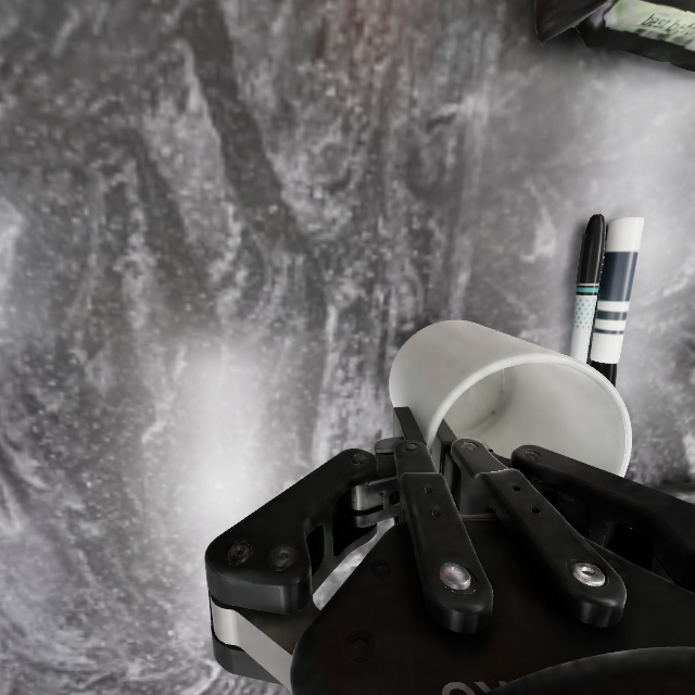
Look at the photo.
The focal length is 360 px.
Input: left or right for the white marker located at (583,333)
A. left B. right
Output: B.
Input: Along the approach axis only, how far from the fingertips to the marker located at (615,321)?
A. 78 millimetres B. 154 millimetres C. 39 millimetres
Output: A.
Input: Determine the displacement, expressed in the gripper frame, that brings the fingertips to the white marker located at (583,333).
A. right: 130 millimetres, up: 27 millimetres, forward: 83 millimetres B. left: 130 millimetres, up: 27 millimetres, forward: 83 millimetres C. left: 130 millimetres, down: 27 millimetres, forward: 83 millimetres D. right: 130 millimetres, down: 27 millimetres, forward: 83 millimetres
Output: A.
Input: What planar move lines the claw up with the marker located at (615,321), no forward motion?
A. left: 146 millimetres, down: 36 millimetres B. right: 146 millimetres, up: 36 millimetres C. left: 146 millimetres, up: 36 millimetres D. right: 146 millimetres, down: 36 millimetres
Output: B.
